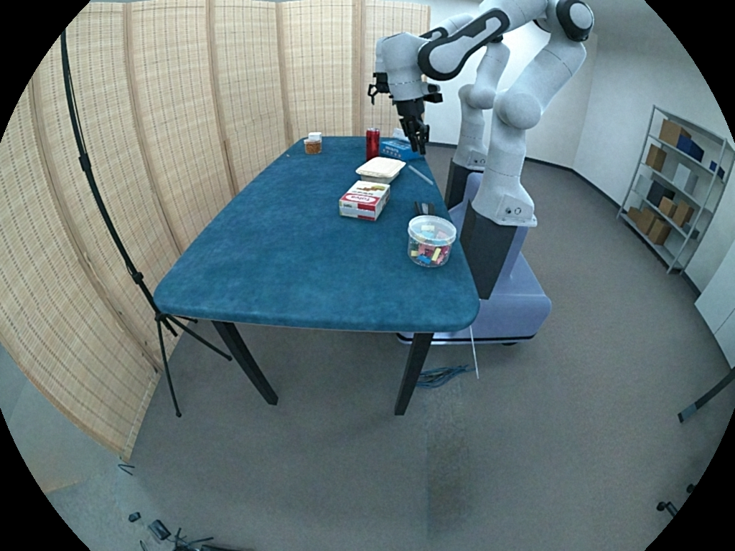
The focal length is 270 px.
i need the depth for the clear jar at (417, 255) 0.553 m
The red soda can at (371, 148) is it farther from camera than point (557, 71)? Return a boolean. True
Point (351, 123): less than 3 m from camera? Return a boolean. True
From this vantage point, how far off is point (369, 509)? 0.707 m
